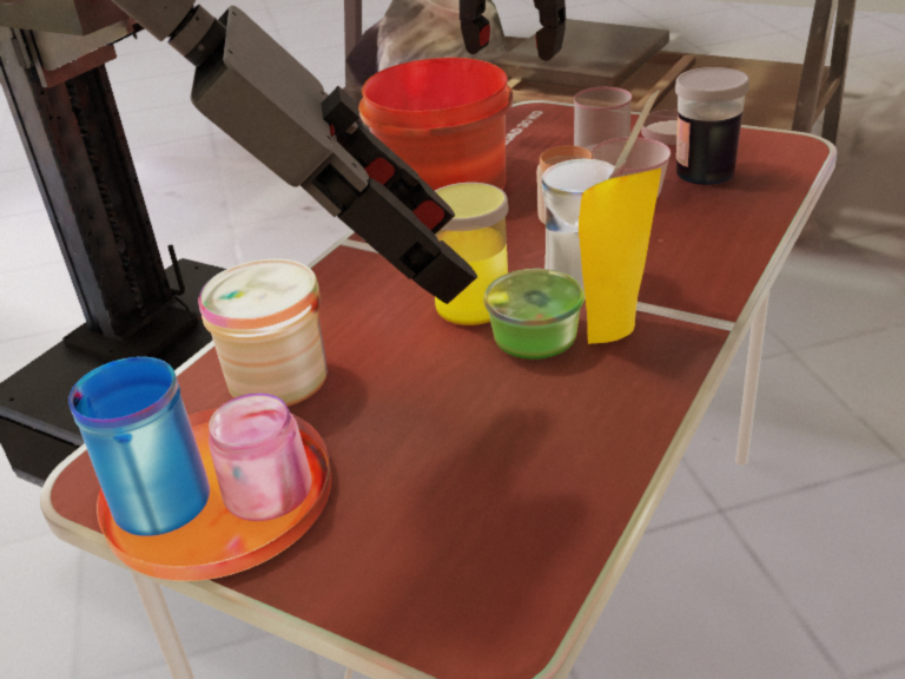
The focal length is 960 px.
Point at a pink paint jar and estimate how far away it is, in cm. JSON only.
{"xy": [270, 470], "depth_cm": 92.6}
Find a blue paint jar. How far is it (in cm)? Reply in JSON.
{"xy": [146, 481], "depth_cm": 91.2}
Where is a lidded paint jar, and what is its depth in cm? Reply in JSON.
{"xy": [256, 360], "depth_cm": 106.6}
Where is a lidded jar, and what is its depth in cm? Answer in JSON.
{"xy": [698, 140], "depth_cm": 144.7}
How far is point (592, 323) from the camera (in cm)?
115.1
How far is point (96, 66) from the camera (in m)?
1.49
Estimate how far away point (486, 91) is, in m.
1.55
